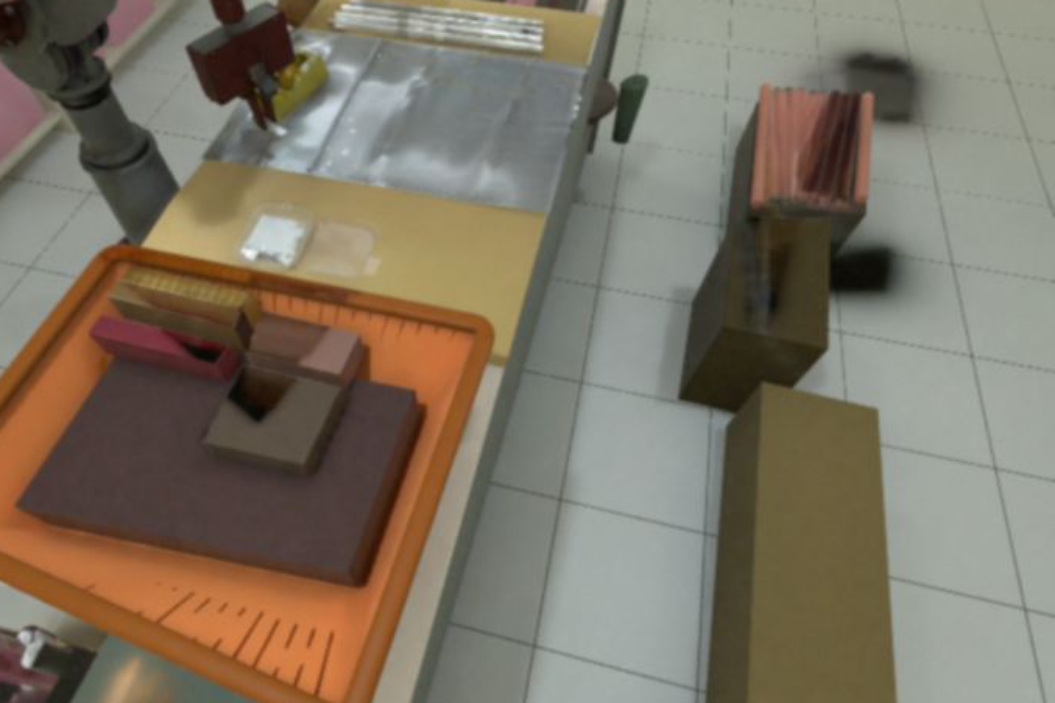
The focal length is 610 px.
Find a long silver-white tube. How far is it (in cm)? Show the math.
Pixel: (460, 41)
Edges: (329, 23), (543, 49)
Size in the image = √((543 - 329)² + (49 - 23)²) = 216 px
True size ≈ 47.0 cm
Distance from the camera = focal length · true size / size in the image = 610 · 47.0 / 216 = 132.7 cm
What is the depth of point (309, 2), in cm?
183.6
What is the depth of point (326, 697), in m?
0.552
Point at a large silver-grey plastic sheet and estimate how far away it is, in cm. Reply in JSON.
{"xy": [298, 147], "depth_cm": 111.8}
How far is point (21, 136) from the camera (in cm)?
229.8
